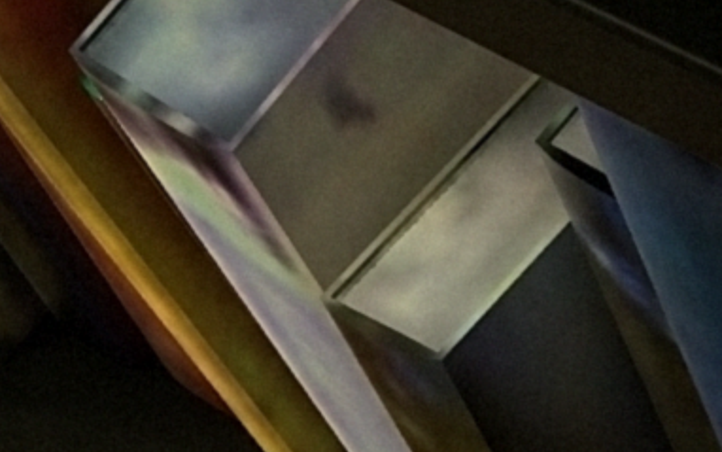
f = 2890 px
Point (384, 207) vs point (603, 14), which is nearer the lens? Answer in a sentence.

Of point (384, 207) and point (603, 14), the one in front from the camera's view is point (603, 14).

Between point (603, 14) and point (284, 186), how far is it? I need it in cm. Answer in a sentence.

Point (603, 14) lies at a distance from point (284, 186) of about 19.0 cm.

depth from camera for point (284, 186)
I need it in cm. Answer in a sentence.

Point (284, 186) appears at a camera distance of 41.1 cm.

camera to point (205, 14) distance pls
I need it in cm. Answer in a sentence.

As far as I can tell, point (205, 14) is 41.2 cm from the camera.

